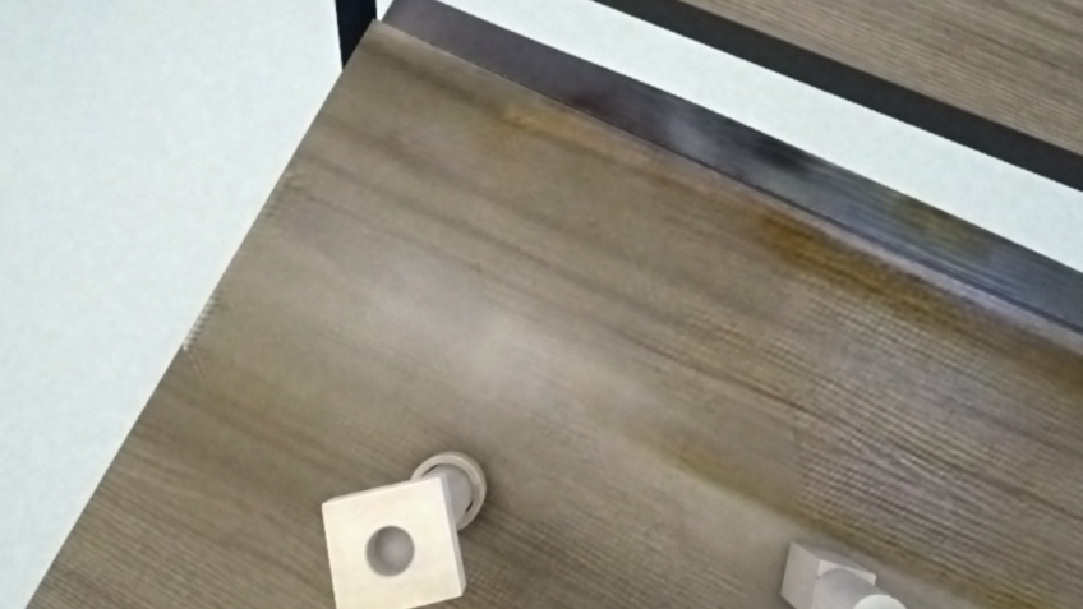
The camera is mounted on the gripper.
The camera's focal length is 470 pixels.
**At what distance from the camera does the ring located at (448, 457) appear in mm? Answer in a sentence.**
The picture puts the ring located at (448, 457) at a depth of 257 millimetres.

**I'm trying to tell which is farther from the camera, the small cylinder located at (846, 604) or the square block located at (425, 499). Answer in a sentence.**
Comparing the square block located at (425, 499) and the small cylinder located at (846, 604), the more distant object is the small cylinder.

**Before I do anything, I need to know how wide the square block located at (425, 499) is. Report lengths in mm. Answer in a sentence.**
The estimated width of the square block located at (425, 499) is 47 millimetres.

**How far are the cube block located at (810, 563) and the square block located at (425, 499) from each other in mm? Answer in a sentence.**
A straight line from the cube block located at (810, 563) to the square block located at (425, 499) would be 203 millimetres long.

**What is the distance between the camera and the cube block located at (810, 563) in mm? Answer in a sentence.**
The estimated depth of the cube block located at (810, 563) from the camera is 243 millimetres.

